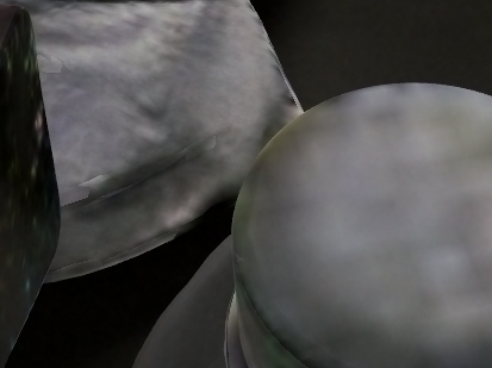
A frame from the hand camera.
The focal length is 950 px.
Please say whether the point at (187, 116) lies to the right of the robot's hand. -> No.
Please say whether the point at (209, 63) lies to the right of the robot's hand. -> No.
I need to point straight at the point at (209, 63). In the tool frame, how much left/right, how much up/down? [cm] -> left by 3.9; down by 9.0
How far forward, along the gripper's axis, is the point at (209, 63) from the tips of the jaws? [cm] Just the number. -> 20.6
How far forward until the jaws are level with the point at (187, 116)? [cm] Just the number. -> 18.4
